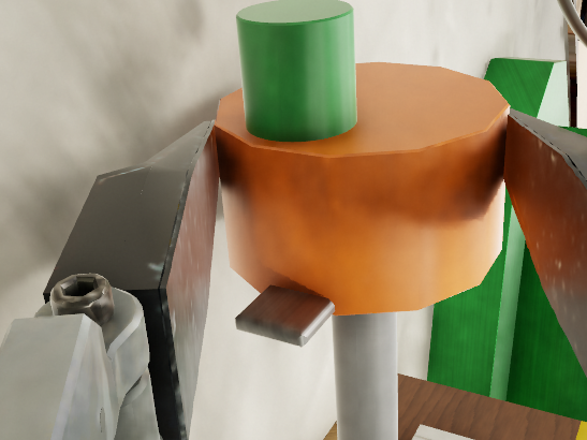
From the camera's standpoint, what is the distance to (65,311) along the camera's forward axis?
6.8 cm

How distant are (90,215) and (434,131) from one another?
2.01 inches

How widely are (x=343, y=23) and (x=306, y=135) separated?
1.6 centimetres

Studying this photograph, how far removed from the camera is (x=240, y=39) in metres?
0.113

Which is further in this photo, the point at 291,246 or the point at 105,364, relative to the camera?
the point at 291,246

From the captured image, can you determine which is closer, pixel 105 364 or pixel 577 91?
pixel 105 364

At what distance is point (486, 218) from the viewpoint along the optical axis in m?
0.123

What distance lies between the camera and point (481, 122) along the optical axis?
11.7 centimetres

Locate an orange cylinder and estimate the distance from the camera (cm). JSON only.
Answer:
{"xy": [312, 204], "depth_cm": 11.4}

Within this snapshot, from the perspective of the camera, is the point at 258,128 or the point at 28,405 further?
the point at 258,128

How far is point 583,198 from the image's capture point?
9.2cm

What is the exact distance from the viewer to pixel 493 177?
12.2 cm

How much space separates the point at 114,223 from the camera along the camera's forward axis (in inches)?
3.49

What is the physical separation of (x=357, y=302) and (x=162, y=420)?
4.3 centimetres

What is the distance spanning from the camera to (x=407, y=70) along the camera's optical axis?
5.67 inches

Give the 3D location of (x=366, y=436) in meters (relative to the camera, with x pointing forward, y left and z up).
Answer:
(0.153, -0.014, -0.041)

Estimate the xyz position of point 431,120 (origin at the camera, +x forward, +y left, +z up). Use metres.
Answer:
(0.119, -0.021, 0.015)
